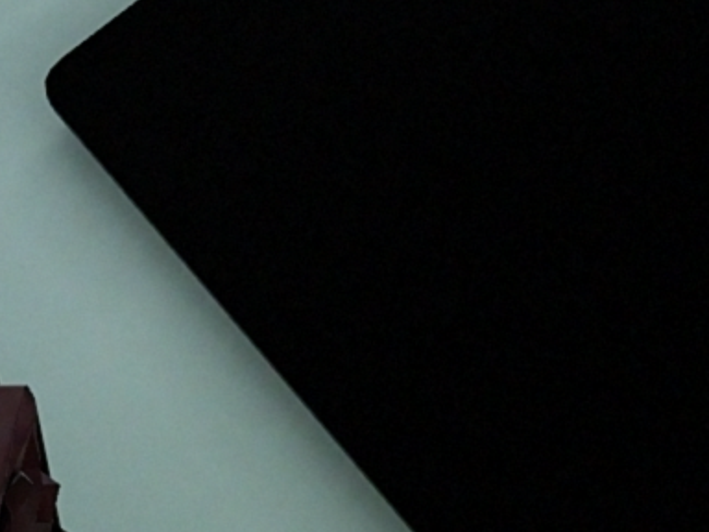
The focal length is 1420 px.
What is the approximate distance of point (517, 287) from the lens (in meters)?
0.208

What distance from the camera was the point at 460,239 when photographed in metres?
0.211

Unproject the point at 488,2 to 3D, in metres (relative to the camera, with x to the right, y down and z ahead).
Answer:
(0.022, -0.043, 0.232)

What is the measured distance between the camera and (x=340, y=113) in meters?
0.218

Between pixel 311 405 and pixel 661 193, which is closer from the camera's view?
pixel 311 405

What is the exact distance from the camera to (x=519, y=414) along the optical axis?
199mm

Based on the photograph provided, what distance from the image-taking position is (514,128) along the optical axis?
8.70 inches

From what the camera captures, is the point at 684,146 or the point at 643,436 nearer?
the point at 643,436

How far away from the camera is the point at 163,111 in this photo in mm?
215

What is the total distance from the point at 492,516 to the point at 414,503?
1.1cm

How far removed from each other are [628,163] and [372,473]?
66mm

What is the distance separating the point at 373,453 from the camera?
193 millimetres

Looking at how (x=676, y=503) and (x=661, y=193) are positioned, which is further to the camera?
(x=661, y=193)

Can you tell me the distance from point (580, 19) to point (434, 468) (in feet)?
0.273

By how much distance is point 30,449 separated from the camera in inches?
3.66

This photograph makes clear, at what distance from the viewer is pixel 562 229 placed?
8.40 inches

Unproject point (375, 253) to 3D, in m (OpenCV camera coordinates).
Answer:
(0.003, -0.002, 0.208)

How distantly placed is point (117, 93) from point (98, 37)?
0.011 metres

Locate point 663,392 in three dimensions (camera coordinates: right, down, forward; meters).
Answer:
(0.045, 0.018, 0.203)

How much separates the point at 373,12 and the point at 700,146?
0.186 feet
